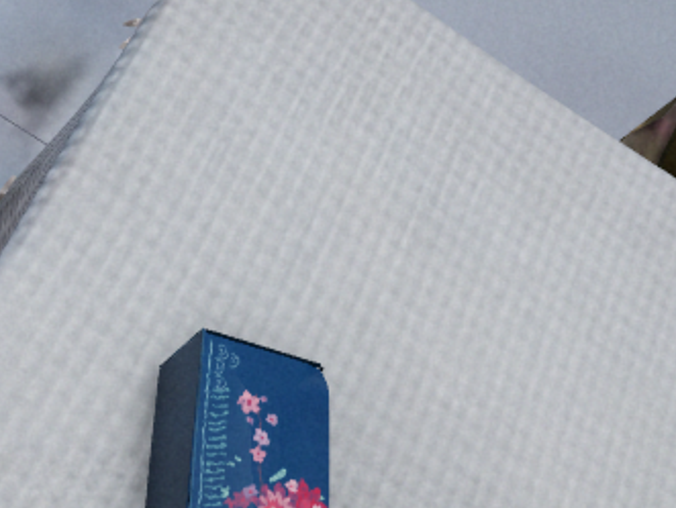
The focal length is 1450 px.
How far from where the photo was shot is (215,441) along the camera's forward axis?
506 millimetres

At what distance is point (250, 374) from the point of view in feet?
1.72

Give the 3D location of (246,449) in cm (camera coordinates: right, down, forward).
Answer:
(-3.3, 7.0, 51.0)

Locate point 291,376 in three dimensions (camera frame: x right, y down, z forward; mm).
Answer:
(-17, 45, 534)

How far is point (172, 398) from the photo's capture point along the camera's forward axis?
52.9 cm

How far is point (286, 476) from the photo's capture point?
514 mm

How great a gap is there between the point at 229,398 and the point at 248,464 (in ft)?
0.08

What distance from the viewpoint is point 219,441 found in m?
0.51

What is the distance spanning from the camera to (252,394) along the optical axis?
0.52 metres

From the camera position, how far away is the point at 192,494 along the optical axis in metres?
0.49

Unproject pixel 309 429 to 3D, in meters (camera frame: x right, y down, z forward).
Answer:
(-0.010, 0.064, 0.528)

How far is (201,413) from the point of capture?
508 mm

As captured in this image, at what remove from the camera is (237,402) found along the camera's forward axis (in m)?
0.52
